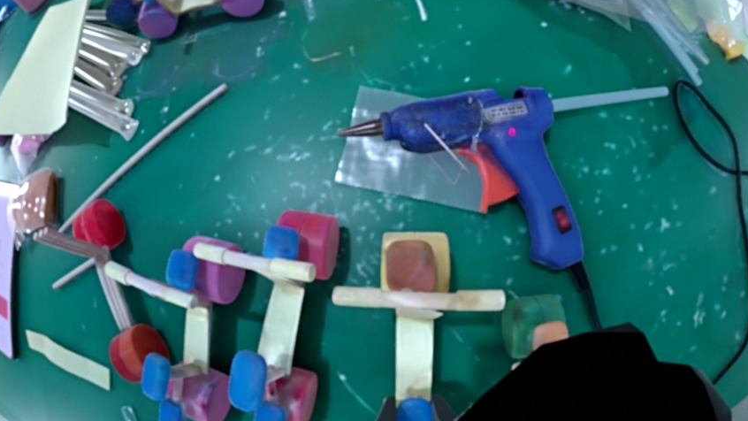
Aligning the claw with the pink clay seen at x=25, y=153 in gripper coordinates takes 0.330 metres left and 0.089 metres up.
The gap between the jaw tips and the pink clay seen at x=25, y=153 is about 0.353 metres.
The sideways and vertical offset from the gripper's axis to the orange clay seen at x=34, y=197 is 0.281 metres left and 0.056 metres up.
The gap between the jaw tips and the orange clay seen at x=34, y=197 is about 0.294 metres.
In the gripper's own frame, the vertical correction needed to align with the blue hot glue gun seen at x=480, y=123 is 0.101 metres up.
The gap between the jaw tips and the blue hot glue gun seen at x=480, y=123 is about 0.138 metres.
